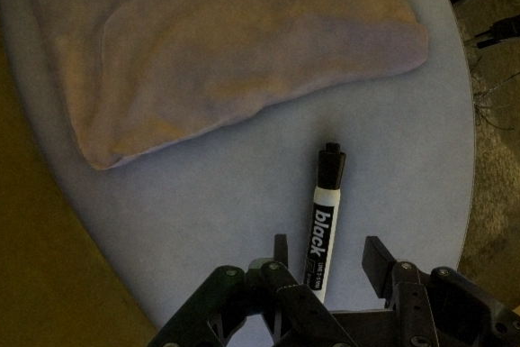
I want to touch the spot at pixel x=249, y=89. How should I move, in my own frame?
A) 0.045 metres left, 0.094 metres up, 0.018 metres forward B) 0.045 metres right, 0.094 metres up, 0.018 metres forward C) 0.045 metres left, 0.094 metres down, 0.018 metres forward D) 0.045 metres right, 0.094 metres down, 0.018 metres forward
A
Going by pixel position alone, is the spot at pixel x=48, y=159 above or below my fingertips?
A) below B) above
B
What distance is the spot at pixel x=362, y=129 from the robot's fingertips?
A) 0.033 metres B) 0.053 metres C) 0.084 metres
C
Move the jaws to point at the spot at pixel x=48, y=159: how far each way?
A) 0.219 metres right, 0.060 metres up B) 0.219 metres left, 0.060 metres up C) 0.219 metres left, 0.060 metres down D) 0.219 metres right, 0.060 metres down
B
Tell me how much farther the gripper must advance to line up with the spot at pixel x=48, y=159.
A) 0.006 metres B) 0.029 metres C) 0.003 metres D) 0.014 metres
B
